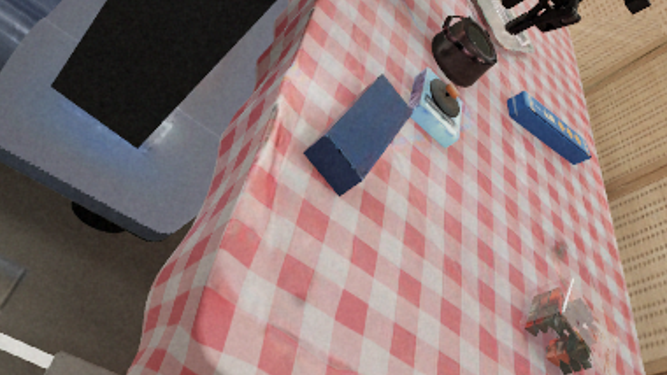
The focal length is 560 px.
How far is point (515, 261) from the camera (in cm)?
74.2
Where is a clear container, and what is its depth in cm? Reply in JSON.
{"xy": [574, 367], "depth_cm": 66.0}
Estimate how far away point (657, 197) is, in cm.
137.6
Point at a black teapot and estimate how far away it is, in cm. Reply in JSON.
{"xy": [457, 56], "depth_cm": 82.0}
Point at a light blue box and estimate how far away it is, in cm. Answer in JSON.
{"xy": [420, 114], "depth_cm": 70.8}
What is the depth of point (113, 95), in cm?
77.1
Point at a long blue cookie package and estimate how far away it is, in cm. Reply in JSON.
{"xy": [532, 114], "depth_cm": 94.5}
